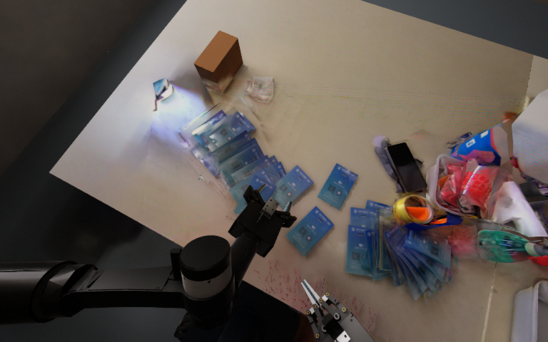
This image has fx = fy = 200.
- the small brown carton located at column 223, row 45 z distance from camera: 0.68 meters
- the red packet located at column 467, row 201 z distance from camera: 0.55 meters
- the surface at column 28, row 297 z distance from camera: 0.22 meters
